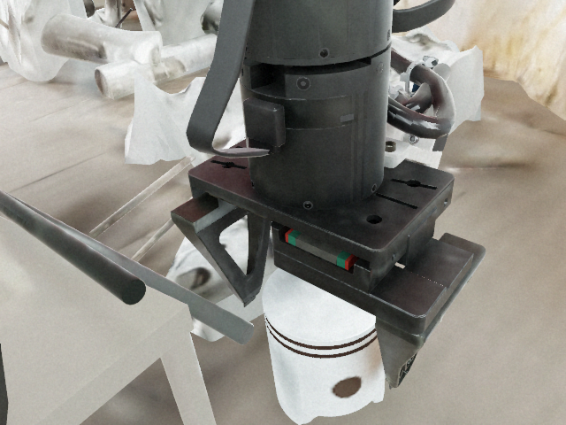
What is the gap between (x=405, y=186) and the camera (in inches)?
8.02

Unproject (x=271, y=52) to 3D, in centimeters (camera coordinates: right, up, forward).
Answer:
(-0.4, 5.2, 16.3)

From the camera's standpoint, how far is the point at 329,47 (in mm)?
159

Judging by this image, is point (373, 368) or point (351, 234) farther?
point (373, 368)

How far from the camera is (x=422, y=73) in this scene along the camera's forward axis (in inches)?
9.77

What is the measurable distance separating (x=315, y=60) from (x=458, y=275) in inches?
3.87

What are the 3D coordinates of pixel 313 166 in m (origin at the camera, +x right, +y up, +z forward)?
(0.011, 0.017, 0.182)

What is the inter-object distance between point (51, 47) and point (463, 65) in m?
0.595

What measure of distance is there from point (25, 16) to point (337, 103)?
69.8cm

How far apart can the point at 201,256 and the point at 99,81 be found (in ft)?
1.560

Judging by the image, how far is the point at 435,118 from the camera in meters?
0.209

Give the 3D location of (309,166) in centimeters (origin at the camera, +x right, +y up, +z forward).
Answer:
(1.0, 1.7, 18.3)

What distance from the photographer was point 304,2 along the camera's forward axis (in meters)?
0.151

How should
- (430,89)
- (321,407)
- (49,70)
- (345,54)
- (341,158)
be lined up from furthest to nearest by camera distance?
(49,70)
(321,407)
(430,89)
(341,158)
(345,54)

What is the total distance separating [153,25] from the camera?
0.759 meters

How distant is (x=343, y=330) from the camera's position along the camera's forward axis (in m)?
0.232

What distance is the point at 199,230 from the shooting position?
0.801 feet

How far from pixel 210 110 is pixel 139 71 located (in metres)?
0.640

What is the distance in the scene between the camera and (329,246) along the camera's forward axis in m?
0.188

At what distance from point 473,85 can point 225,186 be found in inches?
14.54

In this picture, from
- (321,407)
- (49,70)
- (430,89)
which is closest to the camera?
(430,89)

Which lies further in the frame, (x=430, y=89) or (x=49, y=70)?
(x=49, y=70)

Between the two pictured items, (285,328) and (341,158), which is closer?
(341,158)
